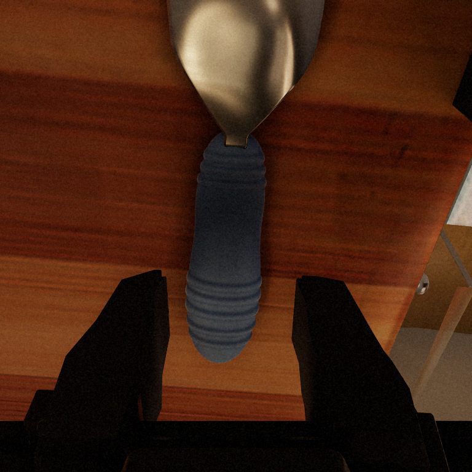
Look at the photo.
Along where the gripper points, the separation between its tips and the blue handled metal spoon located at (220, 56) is 11 millimeters.
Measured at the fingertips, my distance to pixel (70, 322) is 73 millimeters.
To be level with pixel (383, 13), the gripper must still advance 29 millimeters.
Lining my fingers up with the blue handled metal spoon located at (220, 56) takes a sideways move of 3 millimeters left.
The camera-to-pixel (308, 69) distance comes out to 126 millimeters.
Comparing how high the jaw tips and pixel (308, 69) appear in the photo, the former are lower.
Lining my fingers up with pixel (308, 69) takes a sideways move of 18 millimeters right.
